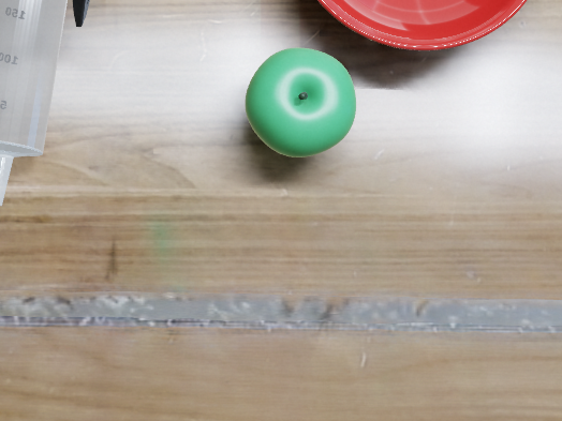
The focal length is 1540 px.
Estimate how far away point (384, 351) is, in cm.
97.2
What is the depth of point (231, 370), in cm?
97.1
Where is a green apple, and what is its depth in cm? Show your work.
Pixel: (292, 108)
Opposite edges: (262, 63), (340, 141)
Span in pixels = √((340 − 262)² + (141 − 63)²) = 110 px
Physical span ≈ 6.8 cm
Depth = focal length × physical span ÷ span in pixels = 1540 × 6.8 ÷ 110 = 95.2 cm
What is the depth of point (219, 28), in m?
1.013
